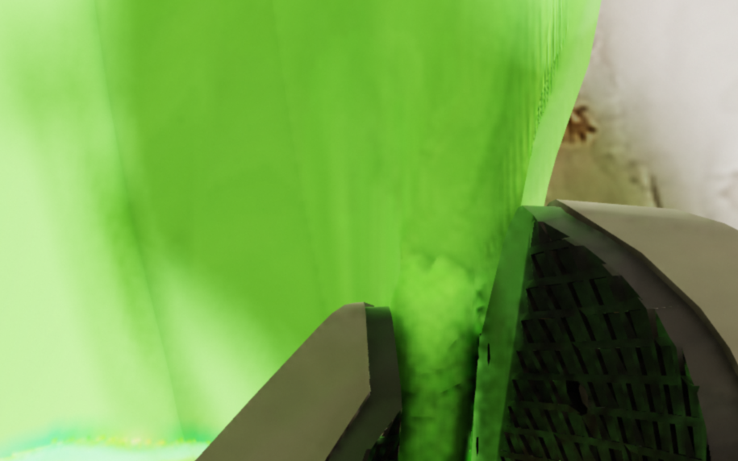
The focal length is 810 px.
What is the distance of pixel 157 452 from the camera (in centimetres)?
19.8

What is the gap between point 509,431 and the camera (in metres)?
0.065

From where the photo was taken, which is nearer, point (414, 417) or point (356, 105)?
point (414, 417)

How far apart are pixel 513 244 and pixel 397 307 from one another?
1.8 cm

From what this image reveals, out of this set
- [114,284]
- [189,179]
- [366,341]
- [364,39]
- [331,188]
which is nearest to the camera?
[366,341]

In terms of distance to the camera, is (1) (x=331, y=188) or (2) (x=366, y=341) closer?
(2) (x=366, y=341)

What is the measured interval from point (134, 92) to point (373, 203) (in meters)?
0.084

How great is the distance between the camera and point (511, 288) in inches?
2.51

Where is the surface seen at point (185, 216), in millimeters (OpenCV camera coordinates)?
(-38, -3, 167)

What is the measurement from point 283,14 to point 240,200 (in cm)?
4.0

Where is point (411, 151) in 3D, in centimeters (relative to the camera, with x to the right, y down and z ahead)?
(0.5, -0.8, 8.8)

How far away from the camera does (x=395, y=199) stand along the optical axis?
0.089 metres

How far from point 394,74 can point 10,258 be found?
0.136 metres

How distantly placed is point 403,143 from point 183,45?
76 millimetres

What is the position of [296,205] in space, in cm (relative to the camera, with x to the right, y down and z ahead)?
(-1.2, -0.4, 13.7)

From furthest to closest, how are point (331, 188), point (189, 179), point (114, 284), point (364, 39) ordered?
point (114, 284)
point (189, 179)
point (331, 188)
point (364, 39)

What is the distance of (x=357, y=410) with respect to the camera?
64 mm

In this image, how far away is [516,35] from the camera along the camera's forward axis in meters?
0.079

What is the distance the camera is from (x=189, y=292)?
17.6cm

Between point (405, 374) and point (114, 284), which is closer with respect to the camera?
point (405, 374)

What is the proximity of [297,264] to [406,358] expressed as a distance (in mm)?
69

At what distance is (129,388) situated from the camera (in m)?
0.194

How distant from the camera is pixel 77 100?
17.8 centimetres
